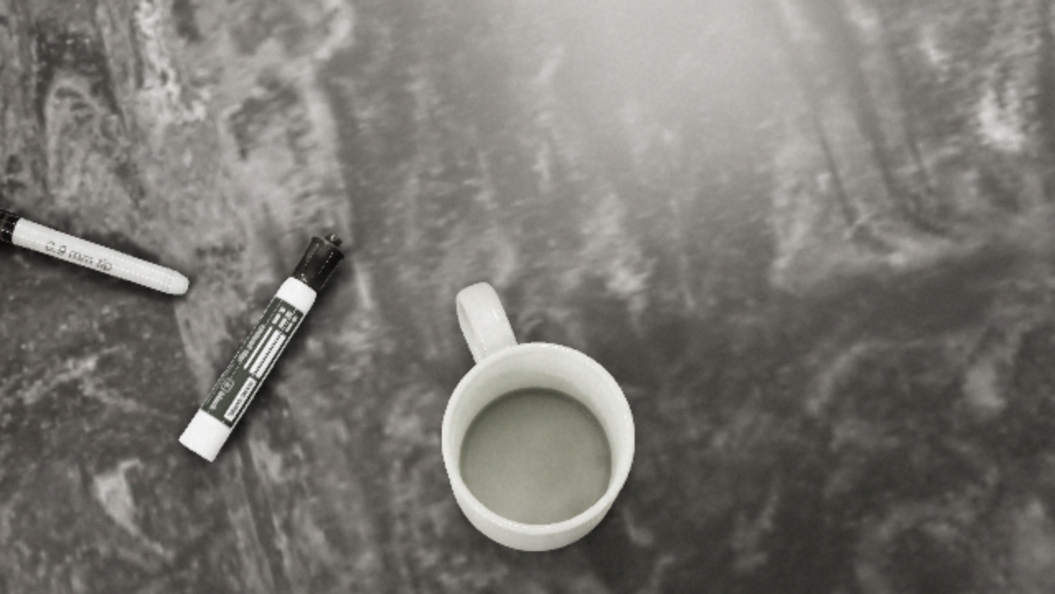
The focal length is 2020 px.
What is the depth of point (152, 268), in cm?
96.3
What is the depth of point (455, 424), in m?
0.887
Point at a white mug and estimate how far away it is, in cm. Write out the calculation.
Pixel: (556, 485)
Endpoints: (446, 410), (634, 431)
Size in the image = √((634 - 446)² + (431 - 410)²) = 189 px
Actual size ≈ 8.1 cm
Distance = focal length · actual size / size in the image = 2020 · 8.1 / 189 = 86.6 cm
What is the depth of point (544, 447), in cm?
95.0
